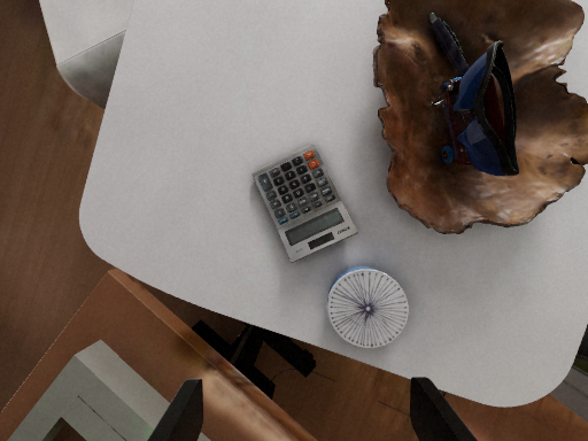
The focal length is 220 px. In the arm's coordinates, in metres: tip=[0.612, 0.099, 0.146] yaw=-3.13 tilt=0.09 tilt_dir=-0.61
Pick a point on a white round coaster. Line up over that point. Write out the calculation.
White round coaster: at (360, 312)
Spot straight below the gripper: (309, 267)
Error right in the image ≈ 0.066 m
Error up in the image ≈ -0.051 m
Image right, in the arm's axes = (cos(yaw), sin(yaw)) = (cos(-3.13), sin(-3.13)) = (-1.000, -0.012)
Image up, in the arm's axes = (-sin(yaw), cos(yaw)) = (0.012, -1.000)
Move = error right × image right + error up × image up = 0.066 × (-1.000, -0.012) + (-0.051) × (0.012, -1.000) = (-0.067, 0.050) m
Goal = tip + move = (0.612, 0.099) + (-0.067, 0.050) = (0.545, 0.149) m
Distance to move = √((-0.067)² + 0.050²) = 0.084 m
Lined up already (within 0.02 m)? 0.084 ≥ 0.02, so no
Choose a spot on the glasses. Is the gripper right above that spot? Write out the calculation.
Glasses: at (490, 155)
Spot straight below the gripper: (309, 267)
Error right in the image ≈ 0.186 m
Error up in the image ≈ 0.136 m
Image right, in the arm's axes = (cos(yaw), sin(yaw)) = (cos(-3.13), sin(-3.13)) = (-1.000, -0.012)
Image up, in the arm's axes = (-sin(yaw), cos(yaw)) = (0.012, -1.000)
Move = error right × image right + error up × image up = 0.186 × (-1.000, -0.012) + 0.136 × (0.012, -1.000) = (-0.184, -0.138) m
Goal = tip + move = (0.612, 0.099) + (-0.184, -0.138) = (0.428, -0.039) m
Distance to move = √((-0.184)² + (-0.138)²) = 0.230 m
Lined up (within 0.02 m)? 0.230 ≥ 0.02, so no
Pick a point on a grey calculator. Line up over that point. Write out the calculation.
Grey calculator: at (300, 186)
Spot straight below the gripper: (309, 267)
Error right in the image ≈ -0.012 m
Error up in the image ≈ 0.116 m
Image right, in the arm's axes = (cos(yaw), sin(yaw)) = (cos(-3.13), sin(-3.13)) = (-1.000, -0.012)
Image up, in the arm's axes = (-sin(yaw), cos(yaw)) = (0.012, -1.000)
Move = error right × image right + error up × image up = -0.012 × (-1.000, -0.012) + 0.116 × (0.012, -1.000) = (0.013, -0.116) m
Goal = tip + move = (0.612, 0.099) + (0.013, -0.116) = (0.625, -0.017) m
Distance to move = √(0.013² + (-0.116)²) = 0.117 m
Lined up already (within 0.02 m)? 0.117 ≥ 0.02, so no
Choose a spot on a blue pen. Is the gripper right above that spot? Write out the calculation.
Blue pen: at (453, 54)
Spot straight below the gripper: (309, 267)
Error right in the image ≈ 0.179 m
Error up in the image ≈ 0.274 m
Image right, in the arm's axes = (cos(yaw), sin(yaw)) = (cos(-3.13), sin(-3.13)) = (-1.000, -0.012)
Image up, in the arm's axes = (-sin(yaw), cos(yaw)) = (0.012, -1.000)
Move = error right × image right + error up × image up = 0.179 × (-1.000, -0.012) + 0.274 × (0.012, -1.000) = (-0.176, -0.276) m
Goal = tip + move = (0.612, 0.099) + (-0.176, -0.276) = (0.436, -0.177) m
Distance to move = √((-0.176)² + (-0.276)²) = 0.327 m
Lined up (within 0.02 m)? 0.327 ≥ 0.02, so no
